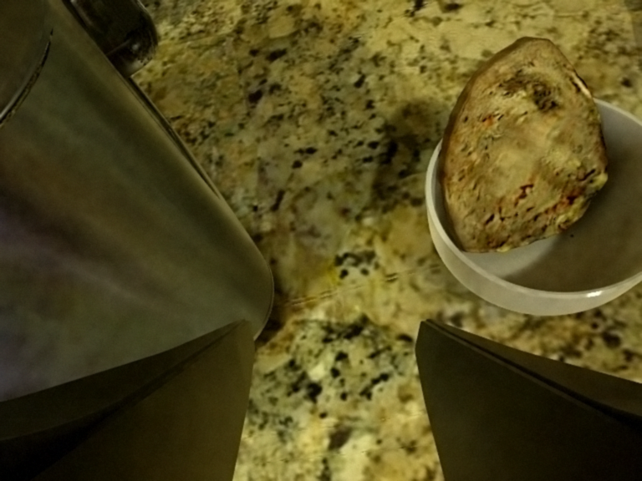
Prompt: What's the depth to point (107, 50)?
Response: roughly 6.4 inches

Prompt: I want the one farther from the camera, point (450, 139) or point (400, 108).
Response: point (400, 108)

Prompt: Depth to point (622, 360), please.
Response: roughly 8.5 inches

